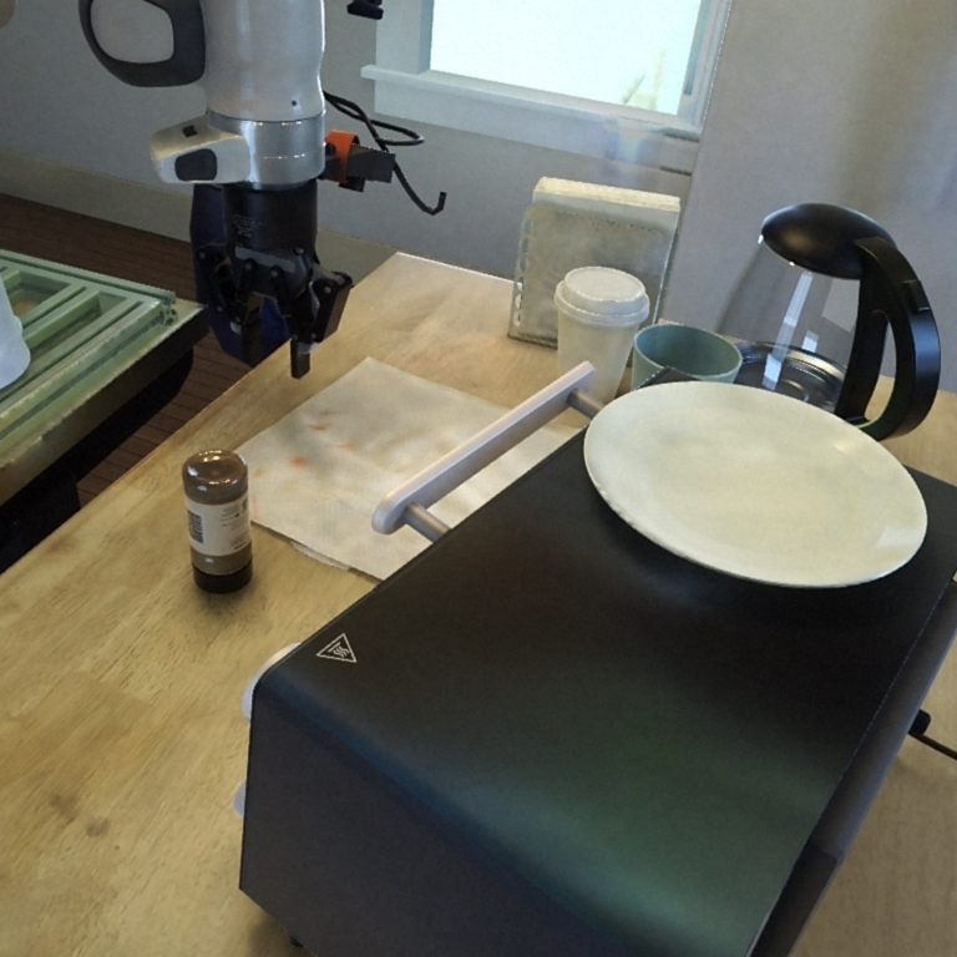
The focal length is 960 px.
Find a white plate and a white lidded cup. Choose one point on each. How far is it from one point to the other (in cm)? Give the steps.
White plate: pixel (692, 486), depth ≈ 50.2 cm
White lidded cup: pixel (597, 295), depth ≈ 88.8 cm
Gap across the image ≈ 17.3 cm
Depth gap = 88.8 - 50.2 = 38.6 cm
Distance = sqrt(gap across the image^2 + depth gap^2) = sqrt(17.3^2 + 38.6^2) = 42.3 cm
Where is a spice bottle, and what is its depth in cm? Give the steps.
Location: (214, 504)
Edges: (213, 450), (220, 574)
Size in pixels = sqrt((220 - 213)^2 + (574 - 450)^2) = 124 px
Physical size ≈ 9.0 cm
Depth = focal length * physical size / size in pixels = 960 * 9.0 / 124 = 69.7 cm
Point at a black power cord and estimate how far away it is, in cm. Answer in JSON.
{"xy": [935, 747], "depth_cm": 62.7}
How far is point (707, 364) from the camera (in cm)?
84.1
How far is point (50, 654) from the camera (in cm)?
65.0
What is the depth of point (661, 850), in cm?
33.7
